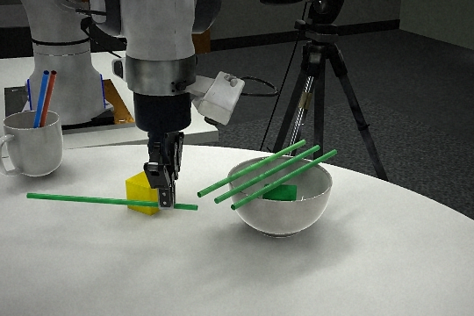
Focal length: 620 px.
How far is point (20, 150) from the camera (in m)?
1.019
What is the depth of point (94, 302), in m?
0.754
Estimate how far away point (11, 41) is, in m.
1.739
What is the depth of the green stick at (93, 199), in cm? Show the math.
Actual size: about 19.4 cm
Opposite edges: (26, 195), (157, 204)
Apparent size = sqrt((157 - 26)^2 + (204 - 195)^2) = 131 px
Distance from the camera = focal length * actual size / apparent size = 620 * 19.4 / 131 = 91.8 cm
